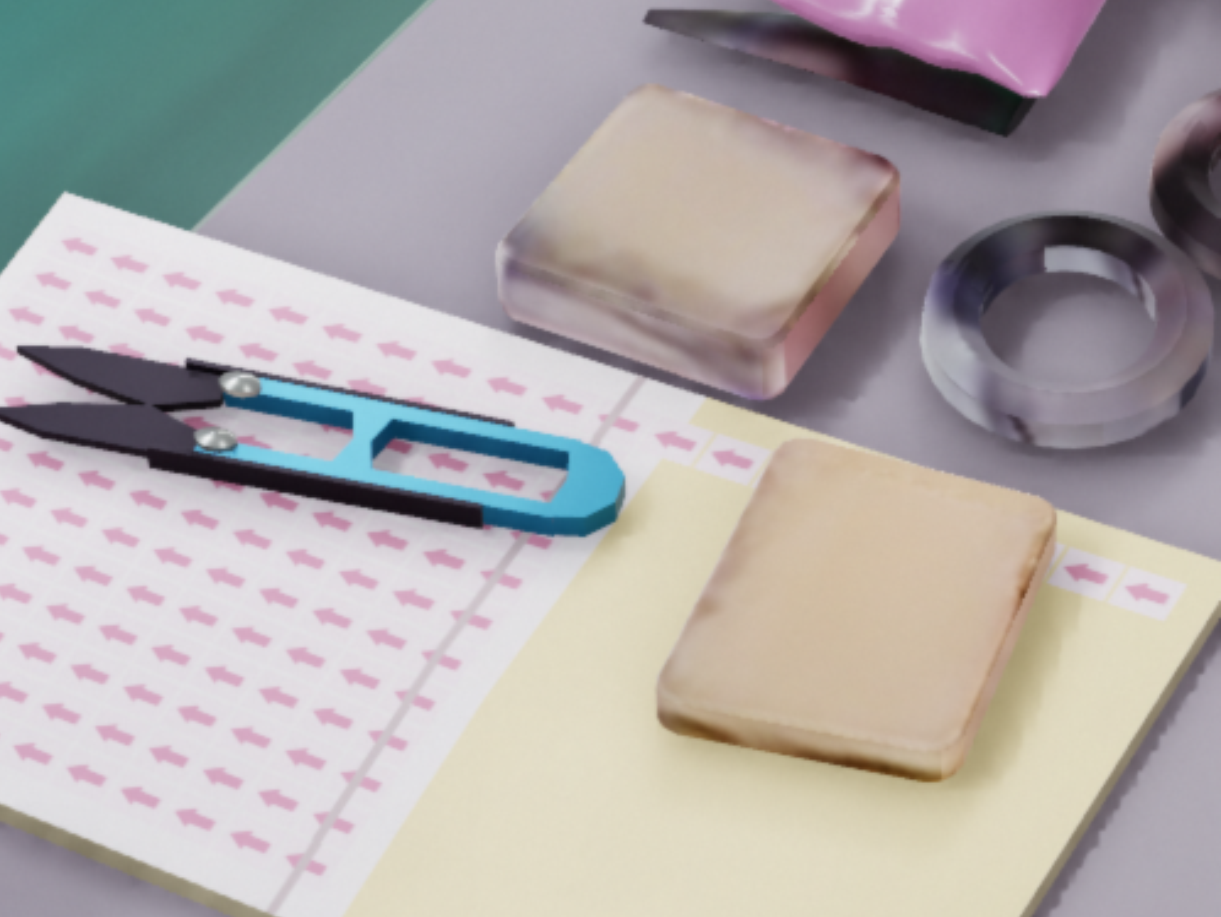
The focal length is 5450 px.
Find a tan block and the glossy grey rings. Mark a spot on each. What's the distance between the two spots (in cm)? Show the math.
Tan block: at (673, 263), depth ≈ 92.3 cm
Glossy grey rings: at (994, 388), depth ≈ 90.4 cm
Offset across the image ≈ 5.6 cm
Depth offset = 92.3 - 90.4 = 1.9 cm
Distance = √(offset across the image² + depth offset²) = √(5.6² + 1.9²) = 5.9 cm
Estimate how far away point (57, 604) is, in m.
0.895
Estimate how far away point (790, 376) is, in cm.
91.8
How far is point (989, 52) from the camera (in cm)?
95.0
